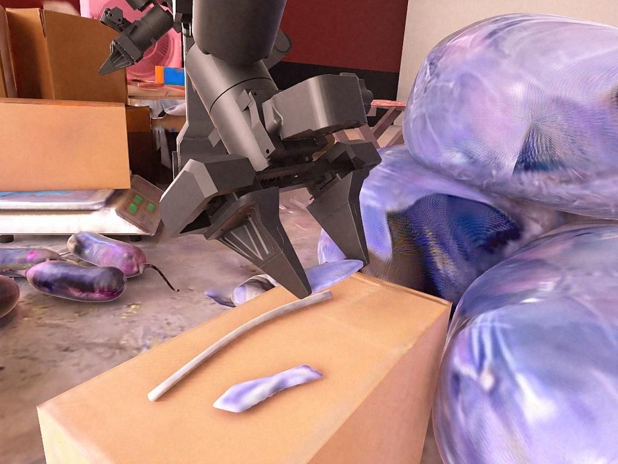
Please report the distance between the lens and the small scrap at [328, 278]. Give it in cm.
Close to 29.7 cm.
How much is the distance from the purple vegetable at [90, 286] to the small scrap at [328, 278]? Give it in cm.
That's roughly 46.3 cm.
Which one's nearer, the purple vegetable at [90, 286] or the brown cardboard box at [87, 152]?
Going with the purple vegetable.
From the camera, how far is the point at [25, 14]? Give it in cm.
I'd say 105.6 cm.
